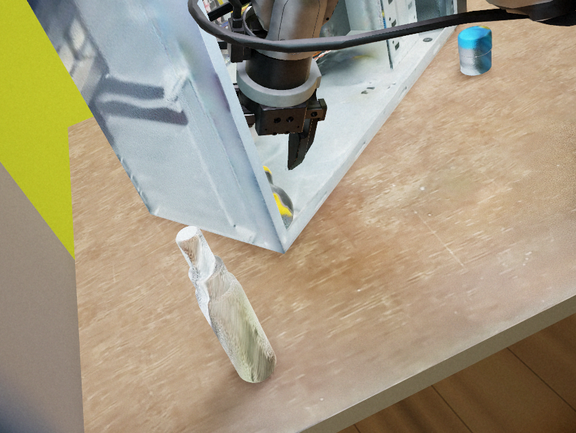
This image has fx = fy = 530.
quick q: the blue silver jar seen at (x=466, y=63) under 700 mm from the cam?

yep

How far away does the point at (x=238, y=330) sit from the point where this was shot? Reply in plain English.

Measured from the camera, the point at (x=238, y=330) is 318 mm away.

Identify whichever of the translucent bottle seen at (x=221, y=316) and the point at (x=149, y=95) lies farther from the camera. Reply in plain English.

Of the pair the translucent bottle seen at (x=221, y=316) and the point at (x=149, y=95), the one farther out is the point at (x=149, y=95).

